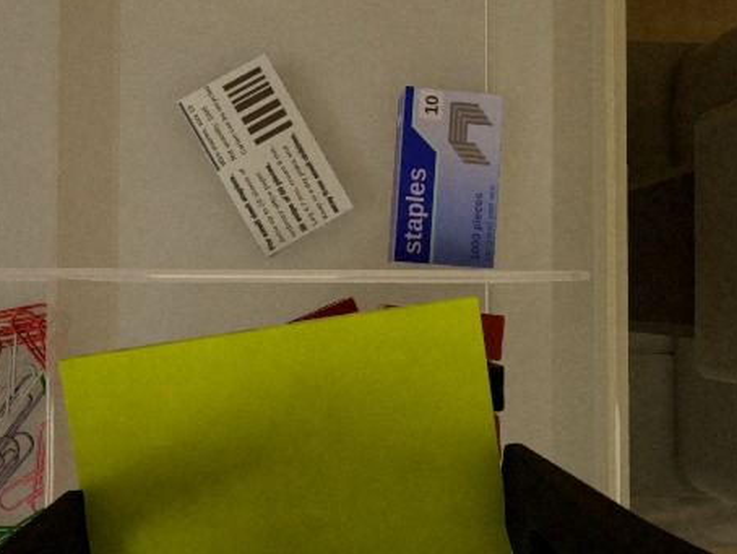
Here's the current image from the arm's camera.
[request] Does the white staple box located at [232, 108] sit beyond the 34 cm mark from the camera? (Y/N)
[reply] N
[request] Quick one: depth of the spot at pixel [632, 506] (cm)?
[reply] 94.6 cm
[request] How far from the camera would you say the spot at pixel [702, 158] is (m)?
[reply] 0.387 m
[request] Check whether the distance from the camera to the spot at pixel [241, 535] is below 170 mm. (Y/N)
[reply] Y
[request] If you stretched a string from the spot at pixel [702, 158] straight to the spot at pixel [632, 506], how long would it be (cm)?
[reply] 72.5 cm
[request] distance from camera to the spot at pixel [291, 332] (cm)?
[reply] 10.7 cm
